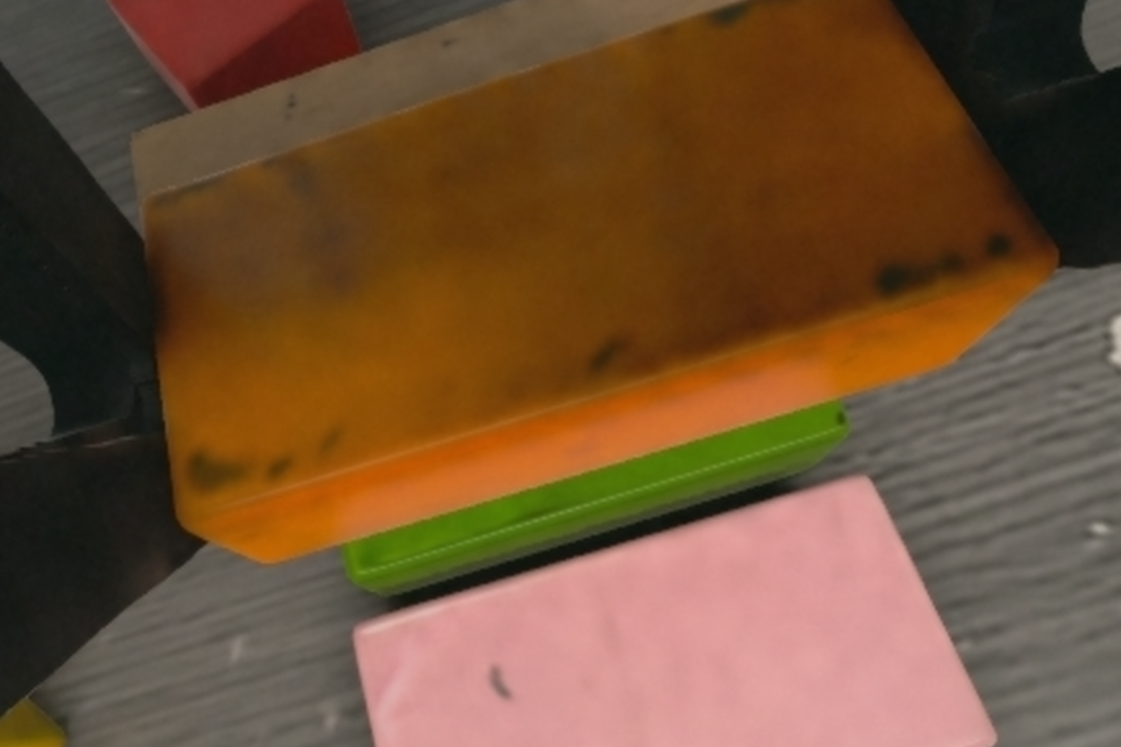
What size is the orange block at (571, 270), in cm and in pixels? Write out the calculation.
True size ≈ 5.6 cm
Edge pixels: (163, 405), (981, 136)
Size in pixels = √((981 − 163)² + (405 − 136)²) = 861 px
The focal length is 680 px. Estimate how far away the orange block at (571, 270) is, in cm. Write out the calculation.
Distance = focal length × true size / size in pixels = 680 × 5.6 / 861 = 4.4 cm
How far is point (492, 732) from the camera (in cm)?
7.2
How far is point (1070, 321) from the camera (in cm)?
9.1
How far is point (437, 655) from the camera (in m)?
0.075
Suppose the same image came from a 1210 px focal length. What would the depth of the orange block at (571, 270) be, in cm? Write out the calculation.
Distance = focal length × true size / size in pixels = 1210 × 5.6 / 861 = 7.9 cm
